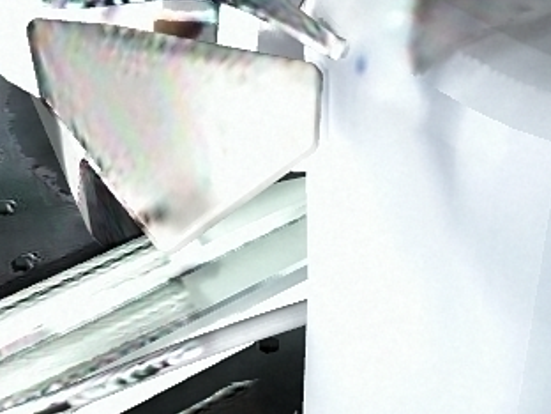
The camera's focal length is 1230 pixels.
Input: Tell me: the spot at (150,27) or the spot at (389,207), which is nearer the camera?
Output: the spot at (389,207)
Input: Estimate the camera's range to the spot at (233,0).
Output: 7.2 inches
Input: For this image, determine the depth of the spot at (442,149).
Output: 7.2 inches
Input: Estimate depth: the spot at (535,195).
Output: 6.9 inches
